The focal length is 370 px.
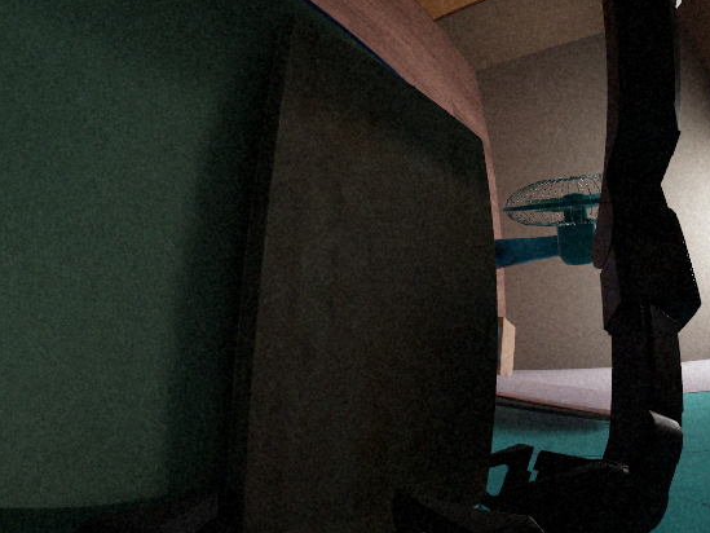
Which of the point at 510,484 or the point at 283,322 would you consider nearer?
the point at 283,322

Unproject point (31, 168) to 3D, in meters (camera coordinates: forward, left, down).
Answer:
(0.090, 0.109, -0.034)

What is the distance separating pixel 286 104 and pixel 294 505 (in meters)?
0.184

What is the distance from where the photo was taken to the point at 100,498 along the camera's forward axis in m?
0.093

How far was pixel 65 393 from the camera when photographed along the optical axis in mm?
93

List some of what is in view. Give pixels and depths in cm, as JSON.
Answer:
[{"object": "wooden cutting board", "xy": [392, 357], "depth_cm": 18.6}]

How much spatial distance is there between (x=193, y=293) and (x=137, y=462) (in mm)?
72

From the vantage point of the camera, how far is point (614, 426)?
0.263 meters

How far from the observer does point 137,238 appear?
122 millimetres

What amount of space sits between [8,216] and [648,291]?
0.462 meters

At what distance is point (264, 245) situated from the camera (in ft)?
0.482

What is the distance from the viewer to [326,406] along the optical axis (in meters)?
0.155

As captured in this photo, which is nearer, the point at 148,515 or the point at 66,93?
the point at 148,515

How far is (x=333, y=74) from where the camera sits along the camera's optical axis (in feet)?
0.631

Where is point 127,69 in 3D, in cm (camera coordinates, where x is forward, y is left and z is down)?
(12.0, 9.3, -8.4)

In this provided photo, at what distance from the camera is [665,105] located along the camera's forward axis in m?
0.281

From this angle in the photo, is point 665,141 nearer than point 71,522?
No

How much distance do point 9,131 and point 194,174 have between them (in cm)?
8.0
